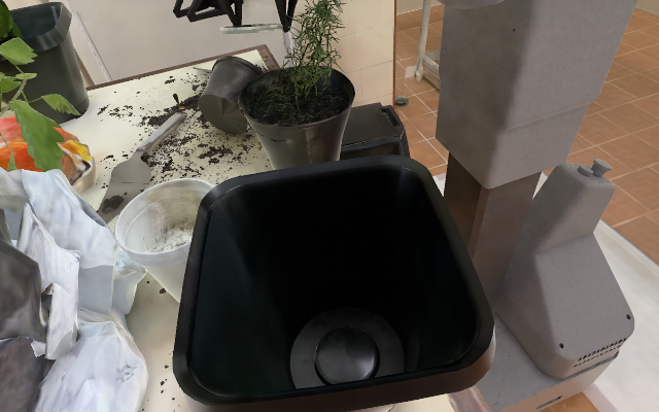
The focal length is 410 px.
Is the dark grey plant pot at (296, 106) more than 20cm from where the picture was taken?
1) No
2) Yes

2) Yes

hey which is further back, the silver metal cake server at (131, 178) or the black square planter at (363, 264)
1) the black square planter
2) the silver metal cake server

2) the silver metal cake server

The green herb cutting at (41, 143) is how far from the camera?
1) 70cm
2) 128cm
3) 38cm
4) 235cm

3) 38cm

